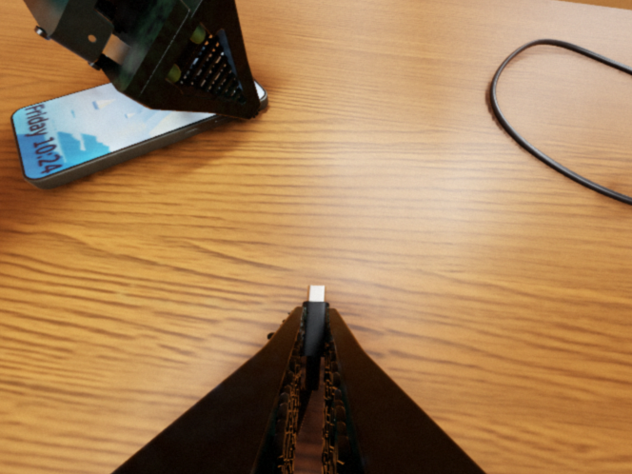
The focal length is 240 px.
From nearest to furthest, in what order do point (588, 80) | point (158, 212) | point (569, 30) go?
point (158, 212) → point (588, 80) → point (569, 30)

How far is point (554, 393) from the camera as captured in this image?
0.108 meters

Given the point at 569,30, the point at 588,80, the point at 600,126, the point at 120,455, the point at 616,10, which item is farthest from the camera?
the point at 616,10

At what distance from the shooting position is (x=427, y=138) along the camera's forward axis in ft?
0.605

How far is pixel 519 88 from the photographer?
21.9cm

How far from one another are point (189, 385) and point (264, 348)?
73 millimetres

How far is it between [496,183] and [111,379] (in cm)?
24.8

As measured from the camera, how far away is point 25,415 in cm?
9.7

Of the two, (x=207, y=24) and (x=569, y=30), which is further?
(x=569, y=30)

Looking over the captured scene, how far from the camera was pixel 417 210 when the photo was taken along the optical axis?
0.503 ft

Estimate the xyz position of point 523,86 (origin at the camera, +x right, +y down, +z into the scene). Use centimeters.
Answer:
(18.9, -13.5, 22.1)

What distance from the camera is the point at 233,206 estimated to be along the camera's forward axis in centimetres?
14.9

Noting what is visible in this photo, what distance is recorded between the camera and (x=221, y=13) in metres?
0.113

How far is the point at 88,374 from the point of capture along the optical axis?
105 millimetres

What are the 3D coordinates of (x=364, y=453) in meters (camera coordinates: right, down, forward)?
(0.007, 0.031, 0.032)

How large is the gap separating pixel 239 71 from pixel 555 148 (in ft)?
0.773

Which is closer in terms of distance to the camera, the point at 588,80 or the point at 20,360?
the point at 20,360

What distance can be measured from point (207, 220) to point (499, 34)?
1.144 ft

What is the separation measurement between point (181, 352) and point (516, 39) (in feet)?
1.329

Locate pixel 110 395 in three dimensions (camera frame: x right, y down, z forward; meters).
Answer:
(-0.090, 0.070, 0.101)

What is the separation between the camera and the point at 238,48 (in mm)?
134

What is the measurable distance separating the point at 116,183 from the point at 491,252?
0.236 metres
